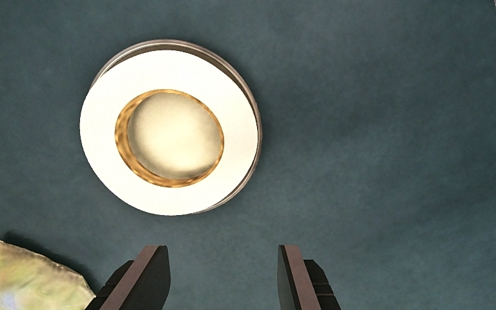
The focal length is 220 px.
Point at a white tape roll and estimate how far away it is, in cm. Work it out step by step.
Location: (144, 79)
Endpoints: (107, 71), (229, 193)
Span in pixels = sqrt((229 - 107)^2 + (193 - 71)^2) = 173 px
Actual span: about 12.0 cm
Distance = focal length * actual span / span in pixels = 220 * 12.0 / 173 = 15.3 cm
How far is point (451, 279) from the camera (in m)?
0.227
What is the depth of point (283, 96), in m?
0.177
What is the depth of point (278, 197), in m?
0.202
